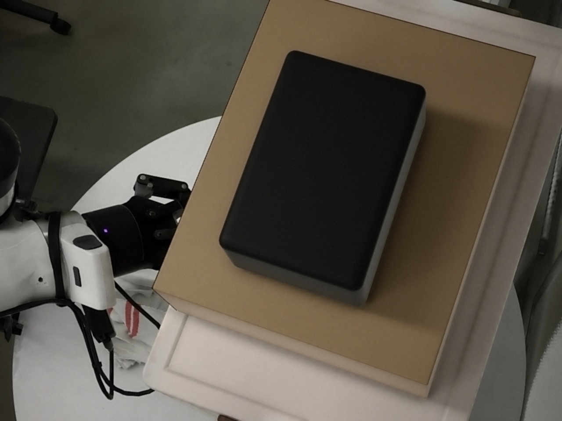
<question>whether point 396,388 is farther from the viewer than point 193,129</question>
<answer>No</answer>
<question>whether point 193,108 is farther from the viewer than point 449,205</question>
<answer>Yes</answer>
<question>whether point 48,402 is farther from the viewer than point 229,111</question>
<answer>Yes</answer>
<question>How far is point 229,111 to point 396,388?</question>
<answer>294mm</answer>
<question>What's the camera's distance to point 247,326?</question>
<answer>872mm</answer>
